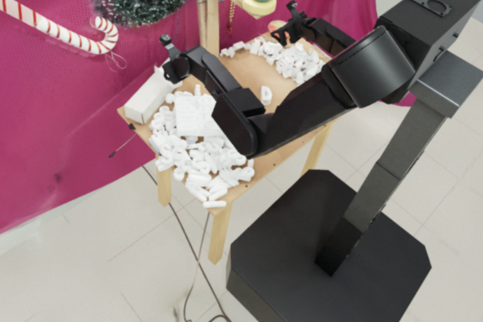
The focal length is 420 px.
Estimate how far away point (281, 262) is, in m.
1.530
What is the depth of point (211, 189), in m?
1.215
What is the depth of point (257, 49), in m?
1.658
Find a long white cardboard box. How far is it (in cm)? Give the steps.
Location: (146, 101)
Opposite edges: (137, 91), (157, 108)
Apparent size = sqrt((157 - 137)^2 + (108 - 91)^2) = 26 px
Actual size: about 8.6 cm
Depth = focal length * actual size / apparent size = 420 * 8.6 / 26 = 138.9 cm
